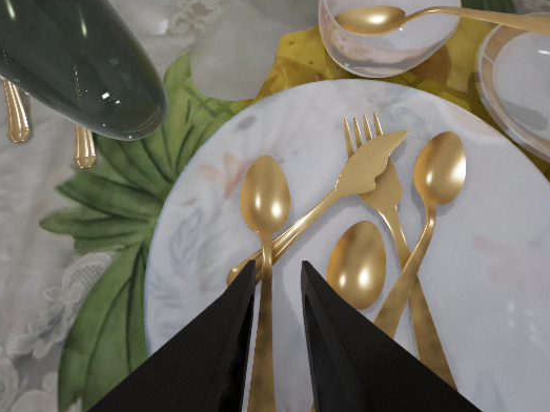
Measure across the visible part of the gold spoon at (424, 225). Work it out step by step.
True size ≈ 12.7 cm
Edge pixels: (401, 315), (450, 131)
Size in pixels = sqrt((450 - 401)^2 + (315 - 131)^2) = 190 px
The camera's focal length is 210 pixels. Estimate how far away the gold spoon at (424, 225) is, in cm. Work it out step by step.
Depth = focal length * true size / size in pixels = 210 * 12.7 / 190 = 14.0 cm
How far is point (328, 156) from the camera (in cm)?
15.7
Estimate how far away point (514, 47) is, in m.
0.17
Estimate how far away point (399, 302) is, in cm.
12.0
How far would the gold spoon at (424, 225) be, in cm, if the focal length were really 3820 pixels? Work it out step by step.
Depth = focal length * true size / size in pixels = 3820 * 12.7 / 190 = 255.3 cm
